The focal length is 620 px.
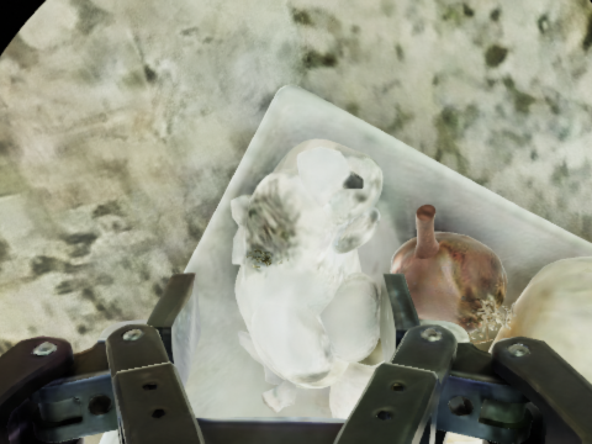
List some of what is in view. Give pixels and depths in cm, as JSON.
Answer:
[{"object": "white lumpy ornament", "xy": [280, 274], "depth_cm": 17.7}]

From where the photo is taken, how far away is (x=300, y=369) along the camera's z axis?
6.81 inches

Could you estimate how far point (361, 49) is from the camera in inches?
8.22

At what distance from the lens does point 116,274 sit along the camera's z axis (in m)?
0.220

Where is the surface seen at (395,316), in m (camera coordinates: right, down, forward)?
(0.025, 0.024, 0.157)

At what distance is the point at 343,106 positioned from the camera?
0.703 feet

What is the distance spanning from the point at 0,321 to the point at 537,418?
0.177 m

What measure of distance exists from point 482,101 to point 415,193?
0.047 meters

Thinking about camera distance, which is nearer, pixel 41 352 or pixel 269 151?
pixel 41 352

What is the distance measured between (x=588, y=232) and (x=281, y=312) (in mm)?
148

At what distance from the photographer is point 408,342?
0.139m

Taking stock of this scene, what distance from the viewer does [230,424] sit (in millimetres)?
117

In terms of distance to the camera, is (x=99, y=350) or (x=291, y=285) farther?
(x=291, y=285)

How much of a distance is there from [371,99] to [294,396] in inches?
4.08

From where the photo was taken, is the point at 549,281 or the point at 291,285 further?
the point at 549,281

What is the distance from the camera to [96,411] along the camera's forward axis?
142 mm

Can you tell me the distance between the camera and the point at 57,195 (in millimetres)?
207

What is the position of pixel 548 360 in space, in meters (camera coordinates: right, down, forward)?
(0.054, 0.030, 0.131)
